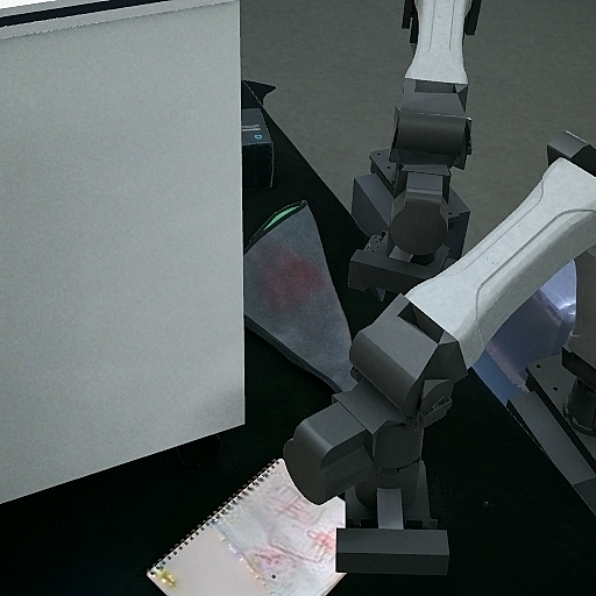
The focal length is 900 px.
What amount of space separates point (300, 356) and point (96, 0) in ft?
2.043

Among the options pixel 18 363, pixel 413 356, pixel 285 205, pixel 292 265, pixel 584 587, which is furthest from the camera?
pixel 285 205

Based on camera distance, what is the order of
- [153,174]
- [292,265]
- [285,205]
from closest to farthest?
[153,174]
[292,265]
[285,205]

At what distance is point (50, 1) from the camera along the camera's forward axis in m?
0.607

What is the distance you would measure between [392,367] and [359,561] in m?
0.163

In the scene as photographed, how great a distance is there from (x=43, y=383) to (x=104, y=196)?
0.209 meters

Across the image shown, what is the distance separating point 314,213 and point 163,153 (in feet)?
2.245

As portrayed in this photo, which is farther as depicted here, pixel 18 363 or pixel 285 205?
pixel 285 205

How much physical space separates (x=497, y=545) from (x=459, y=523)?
0.047 m

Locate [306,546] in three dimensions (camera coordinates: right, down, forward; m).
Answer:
(0.009, 0.266, 0.968)

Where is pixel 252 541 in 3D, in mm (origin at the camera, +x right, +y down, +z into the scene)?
(-49, 262, 970)

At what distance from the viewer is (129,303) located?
2.690 feet

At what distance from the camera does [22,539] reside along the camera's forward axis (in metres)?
0.968

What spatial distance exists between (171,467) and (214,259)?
32.3cm

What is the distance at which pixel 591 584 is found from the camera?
3.117 feet

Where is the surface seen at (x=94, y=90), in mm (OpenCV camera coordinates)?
(-150, -154, 669)

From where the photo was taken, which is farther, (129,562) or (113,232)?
(129,562)

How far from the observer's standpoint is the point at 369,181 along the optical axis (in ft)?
4.829

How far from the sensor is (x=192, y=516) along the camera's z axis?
39.21 inches

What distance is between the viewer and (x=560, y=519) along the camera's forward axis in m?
1.008

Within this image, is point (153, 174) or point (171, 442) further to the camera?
point (171, 442)

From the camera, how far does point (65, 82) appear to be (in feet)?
2.149

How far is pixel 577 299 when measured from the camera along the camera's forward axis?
91.0cm
